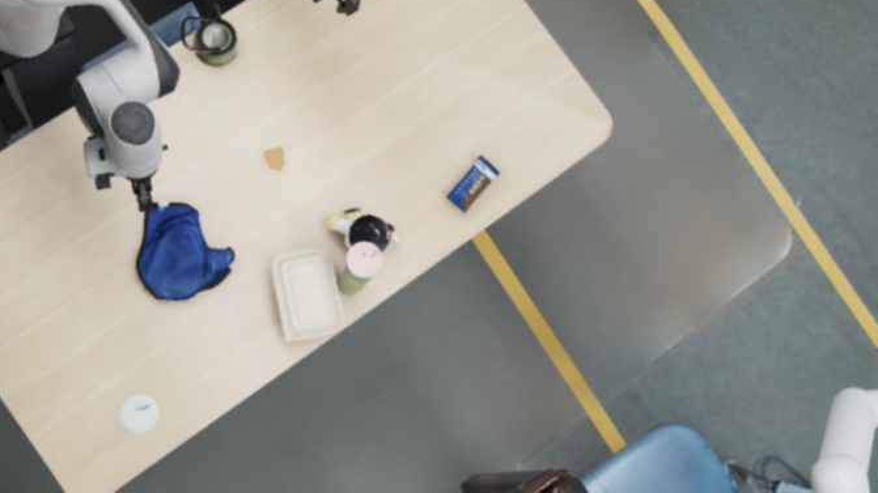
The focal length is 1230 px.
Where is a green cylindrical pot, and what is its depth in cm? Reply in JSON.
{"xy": [208, 43], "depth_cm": 258.7}
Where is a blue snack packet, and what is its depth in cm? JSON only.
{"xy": [479, 175], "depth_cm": 259.1}
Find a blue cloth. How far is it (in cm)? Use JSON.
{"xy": [177, 247], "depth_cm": 242.8}
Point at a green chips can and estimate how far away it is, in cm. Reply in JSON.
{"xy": [344, 277], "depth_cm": 241.0}
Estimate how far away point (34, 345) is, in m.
2.409
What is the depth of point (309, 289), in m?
2.455
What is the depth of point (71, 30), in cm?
253.9
